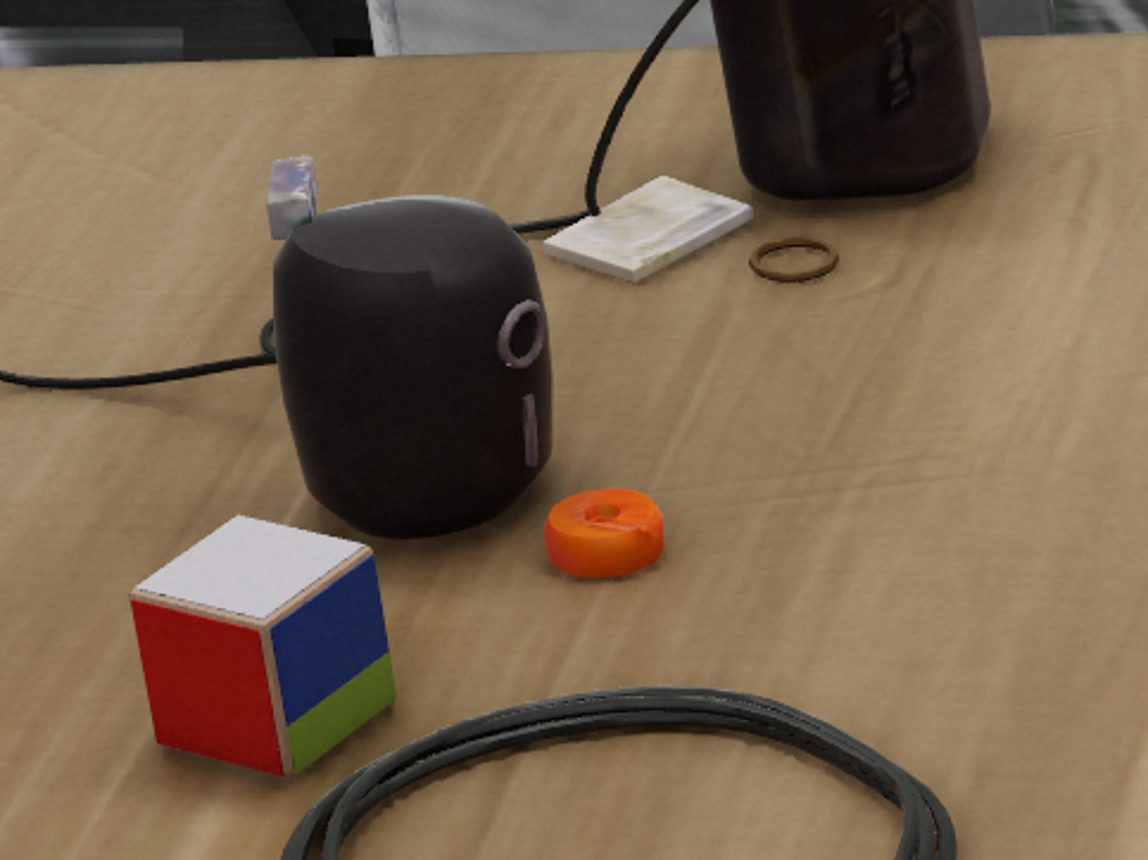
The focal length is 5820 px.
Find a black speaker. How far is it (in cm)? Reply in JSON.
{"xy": [402, 367], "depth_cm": 187.0}
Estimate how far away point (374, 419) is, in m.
1.881
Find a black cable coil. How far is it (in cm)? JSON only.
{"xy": [352, 792], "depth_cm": 175.6}
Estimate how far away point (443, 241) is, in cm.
188.4
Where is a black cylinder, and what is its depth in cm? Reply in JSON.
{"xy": [871, 103], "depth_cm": 206.9}
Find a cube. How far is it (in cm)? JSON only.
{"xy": [303, 647], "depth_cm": 177.7}
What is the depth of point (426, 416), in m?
1.879
